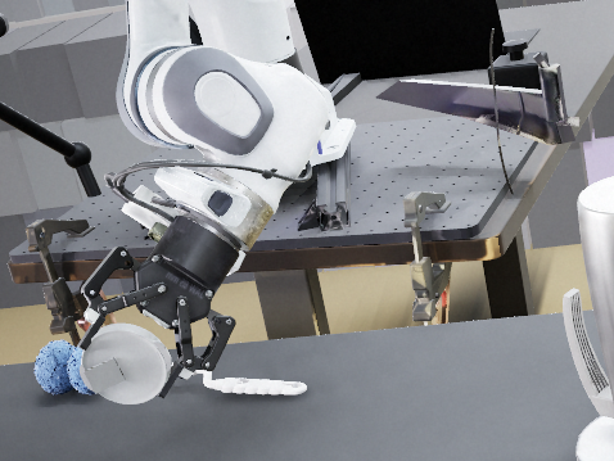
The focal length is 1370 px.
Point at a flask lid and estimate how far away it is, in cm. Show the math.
Location: (114, 357)
Edges: (88, 345), (165, 384)
Size in the image = √((165 - 88)² + (384 - 345)²) = 86 px
Physical size ≈ 8.3 cm
Depth = focal length · physical size / size in the image = 1370 · 8.3 / 86 = 132.2 cm
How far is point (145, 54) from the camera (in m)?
1.39
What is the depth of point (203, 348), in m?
1.64
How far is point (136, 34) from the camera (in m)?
1.39
